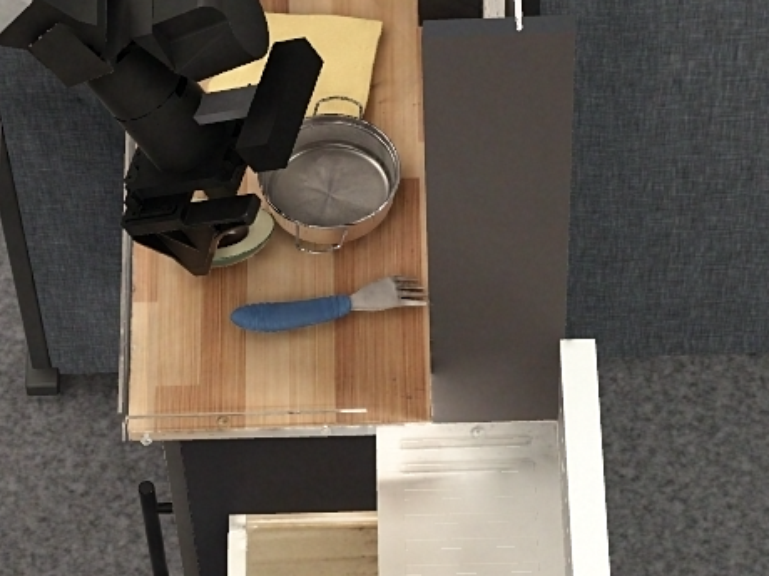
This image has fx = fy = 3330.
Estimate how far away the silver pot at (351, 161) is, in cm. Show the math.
Actual size ~ 9.9 cm
Edges: (277, 222), (384, 133)
Apparent size = sqrt((384 - 277)**2 + (222 - 133)**2) = 139 px
Distance from the camera = focal length * actual size / apparent size = 3330 * 9.9 / 139 = 237.2 cm
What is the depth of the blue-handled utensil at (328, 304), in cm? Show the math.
Actual size ~ 13.4 cm
Edges: (234, 322), (424, 287)
Apparent size = sqrt((424 - 234)**2 + (322 - 287)**2) = 193 px
Distance from the camera = focal length * actual size / apparent size = 3330 * 13.4 / 193 = 231.2 cm
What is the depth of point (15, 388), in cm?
298.5
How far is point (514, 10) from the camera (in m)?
1.90
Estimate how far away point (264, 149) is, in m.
2.12
